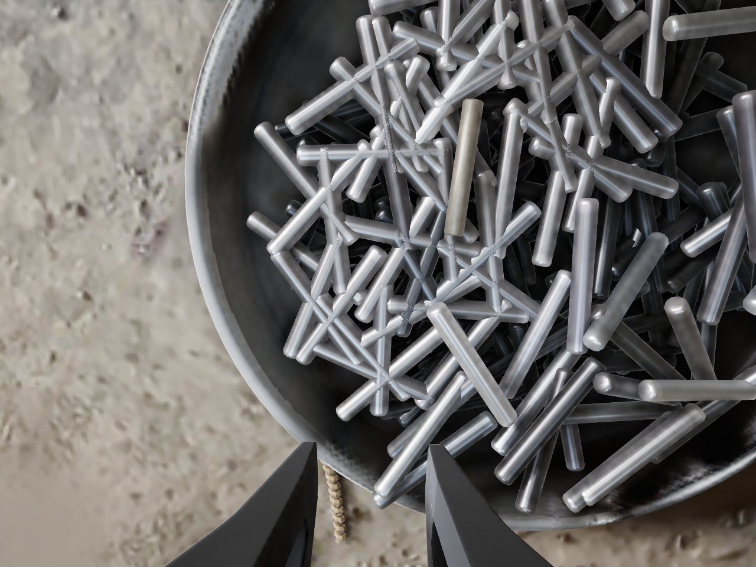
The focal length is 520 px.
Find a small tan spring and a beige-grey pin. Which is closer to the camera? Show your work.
Small tan spring: at (333, 495), depth ≈ 23.4 cm
Beige-grey pin: at (465, 147), depth ≈ 17.5 cm
Comparison: 17.5 < 23.4
Closer to the camera: beige-grey pin
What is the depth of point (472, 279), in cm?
19.0
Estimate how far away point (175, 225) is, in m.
0.217
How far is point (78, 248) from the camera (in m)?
0.221
